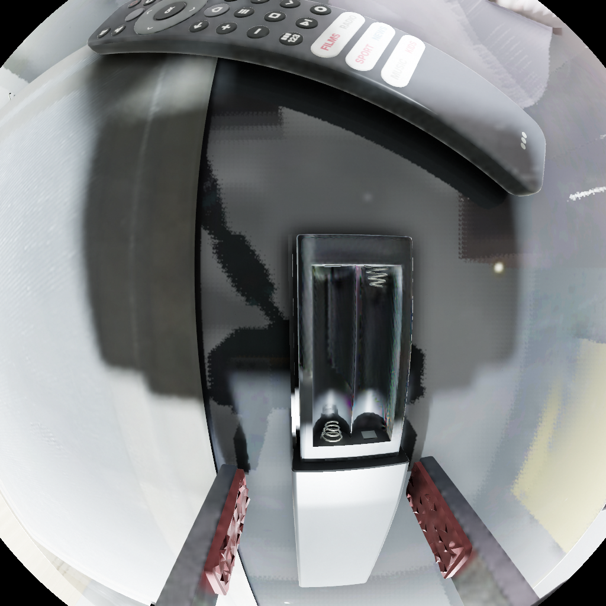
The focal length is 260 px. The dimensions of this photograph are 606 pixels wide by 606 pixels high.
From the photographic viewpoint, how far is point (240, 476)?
0.223 ft

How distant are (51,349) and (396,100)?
0.517 feet

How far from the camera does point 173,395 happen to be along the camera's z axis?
7.6 cm

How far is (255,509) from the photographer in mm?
84

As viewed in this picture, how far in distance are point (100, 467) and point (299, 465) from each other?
10.0 centimetres

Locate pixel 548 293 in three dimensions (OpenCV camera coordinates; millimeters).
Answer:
(101, -4, 75)

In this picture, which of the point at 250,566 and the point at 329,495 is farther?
the point at 250,566

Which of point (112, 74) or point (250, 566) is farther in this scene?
point (250, 566)

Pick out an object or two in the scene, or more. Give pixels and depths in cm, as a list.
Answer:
- large remote (439,79): 5.3 cm

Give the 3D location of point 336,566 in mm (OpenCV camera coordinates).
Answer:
(14, 111, 71)

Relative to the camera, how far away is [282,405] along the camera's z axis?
0.079 meters

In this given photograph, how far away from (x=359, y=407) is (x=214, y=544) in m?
0.055

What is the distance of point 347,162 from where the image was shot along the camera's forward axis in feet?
0.237

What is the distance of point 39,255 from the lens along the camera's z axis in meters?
0.072

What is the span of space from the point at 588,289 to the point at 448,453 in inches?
4.18

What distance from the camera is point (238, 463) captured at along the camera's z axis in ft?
0.267

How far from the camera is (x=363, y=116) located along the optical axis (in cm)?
7.1

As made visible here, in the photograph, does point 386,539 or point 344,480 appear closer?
point 344,480
